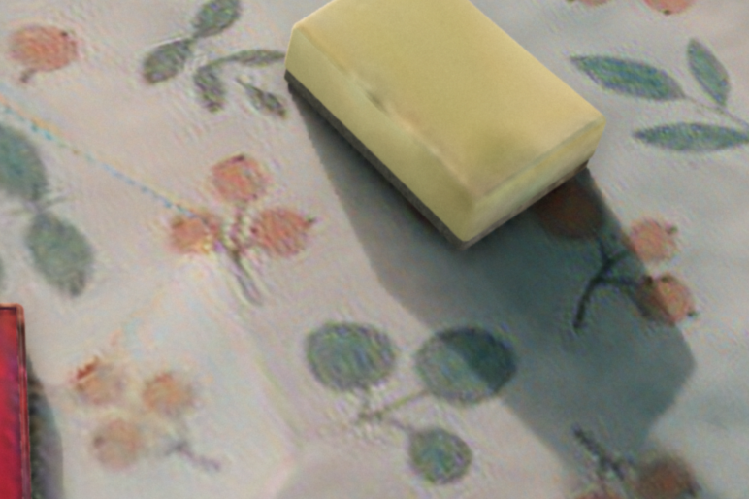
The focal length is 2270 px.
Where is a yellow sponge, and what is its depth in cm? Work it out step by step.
Position in the image: (508, 145)
Edges: (372, 164), (503, 31)
Span in pixels = sqrt((503 - 372)^2 + (164 - 31)^2) = 187 px
Real span: about 6.9 cm
Depth = focal length * real span / span in pixels = 2270 * 6.9 / 187 = 83.8 cm
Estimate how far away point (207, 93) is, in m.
0.826
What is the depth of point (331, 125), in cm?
82.8
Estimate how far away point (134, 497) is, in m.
0.724
